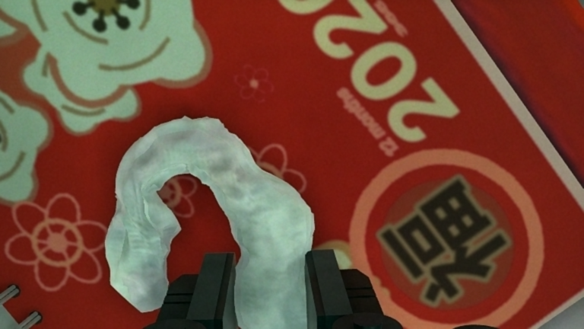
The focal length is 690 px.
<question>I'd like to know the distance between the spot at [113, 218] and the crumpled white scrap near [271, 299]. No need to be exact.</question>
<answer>approx. 4 cm</answer>
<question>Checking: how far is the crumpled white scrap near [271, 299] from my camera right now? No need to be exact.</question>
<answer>approx. 15 cm</answer>
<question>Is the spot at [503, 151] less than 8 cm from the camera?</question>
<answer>no</answer>
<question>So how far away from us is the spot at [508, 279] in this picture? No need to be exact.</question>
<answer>approx. 18 cm</answer>
